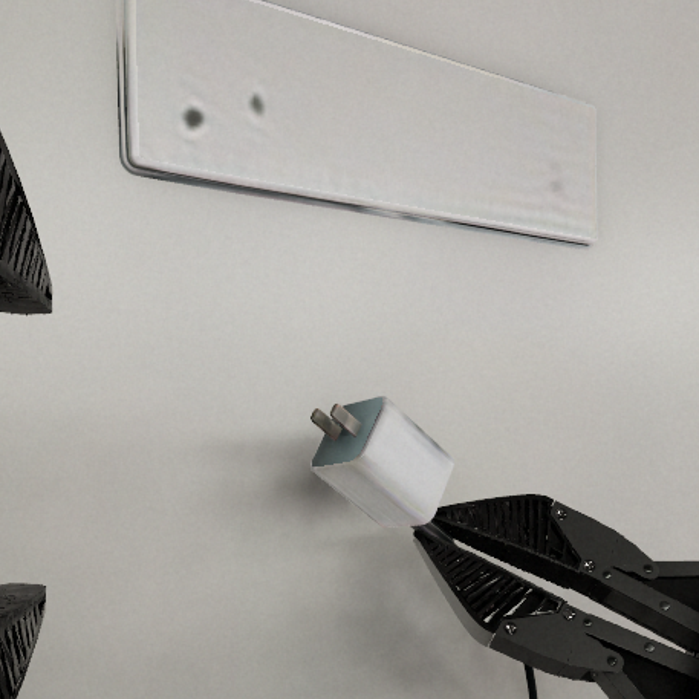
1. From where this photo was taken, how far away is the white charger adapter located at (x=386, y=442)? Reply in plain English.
That's 36.4 centimeters.
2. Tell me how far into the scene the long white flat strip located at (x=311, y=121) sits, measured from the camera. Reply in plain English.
Roughly 42.6 centimeters from the viewpoint.
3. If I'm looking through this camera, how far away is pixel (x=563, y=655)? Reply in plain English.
Depth: 35.2 centimeters.
